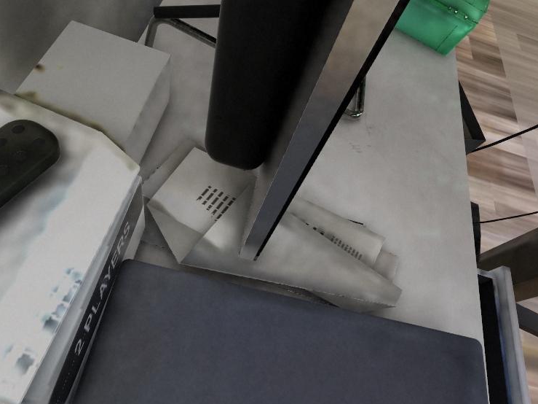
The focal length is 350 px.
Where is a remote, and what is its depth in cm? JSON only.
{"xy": [19, 151], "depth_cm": 22.2}
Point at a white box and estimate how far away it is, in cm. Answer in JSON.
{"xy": [74, 375], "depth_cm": 22.4}
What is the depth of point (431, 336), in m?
0.30
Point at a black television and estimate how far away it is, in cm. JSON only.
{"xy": [266, 114], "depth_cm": 24.6}
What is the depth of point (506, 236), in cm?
124.3
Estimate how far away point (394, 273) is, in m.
0.37
